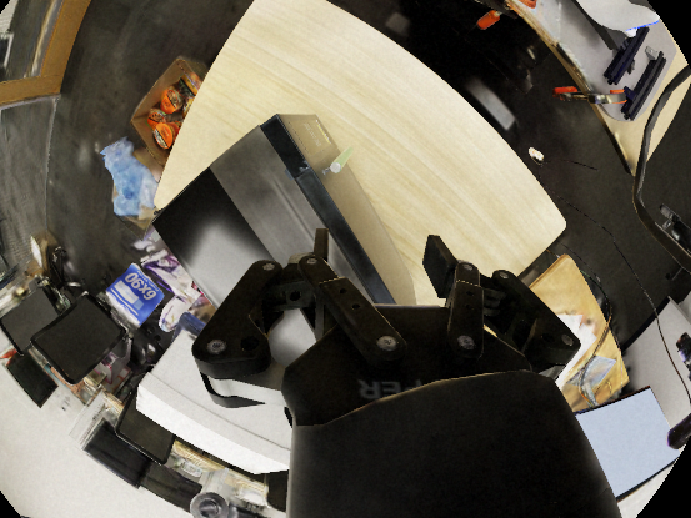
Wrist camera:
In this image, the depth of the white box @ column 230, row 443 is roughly 63 centimetres.
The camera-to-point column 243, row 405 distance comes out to 8 centimetres.
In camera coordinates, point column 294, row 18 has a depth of 42 centimetres.
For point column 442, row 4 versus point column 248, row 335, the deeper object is point column 442, row 4.
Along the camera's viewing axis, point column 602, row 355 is 66 centimetres out.
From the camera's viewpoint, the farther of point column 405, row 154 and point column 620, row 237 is point column 620, row 237.
